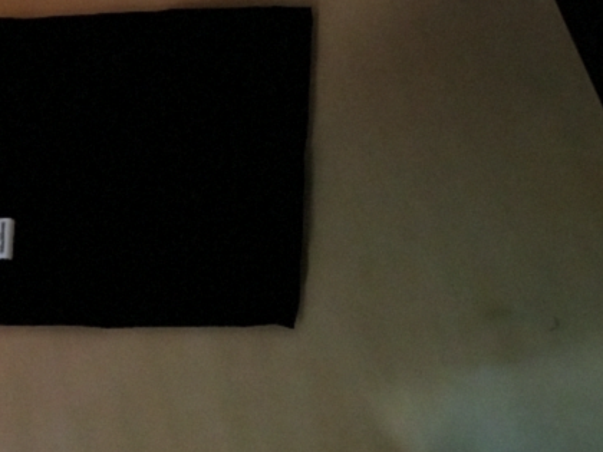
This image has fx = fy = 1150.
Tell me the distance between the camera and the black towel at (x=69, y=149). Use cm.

104.4 cm

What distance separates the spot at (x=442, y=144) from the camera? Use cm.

100.5 cm

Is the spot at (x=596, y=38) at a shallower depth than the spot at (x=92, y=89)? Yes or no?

No

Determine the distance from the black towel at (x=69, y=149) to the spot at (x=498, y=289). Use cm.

40.3 cm

